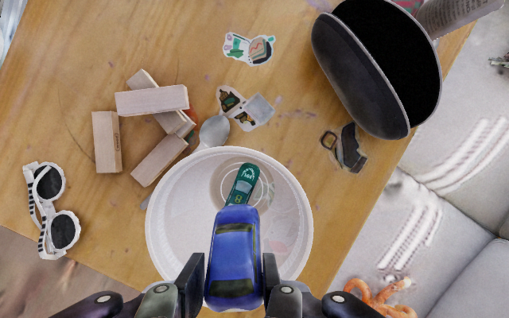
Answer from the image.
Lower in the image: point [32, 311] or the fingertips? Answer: In the image, point [32, 311] appears lower than the fingertips.
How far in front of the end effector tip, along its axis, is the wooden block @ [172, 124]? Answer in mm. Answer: That'd be 127 millimetres.
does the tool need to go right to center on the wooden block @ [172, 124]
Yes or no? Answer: No.
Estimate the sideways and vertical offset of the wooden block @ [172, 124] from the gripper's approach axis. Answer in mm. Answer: Go 83 millimetres left and 106 millimetres up.
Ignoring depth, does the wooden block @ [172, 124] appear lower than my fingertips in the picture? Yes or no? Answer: No.
